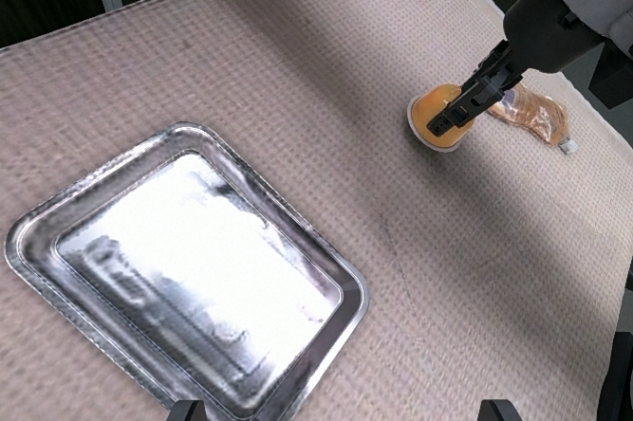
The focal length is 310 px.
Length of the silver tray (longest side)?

It's about 25.1 centimetres long.

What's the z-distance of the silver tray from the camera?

Approximately 26.7 centimetres.

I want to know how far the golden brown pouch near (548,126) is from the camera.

The depth is 51.0 centimetres.

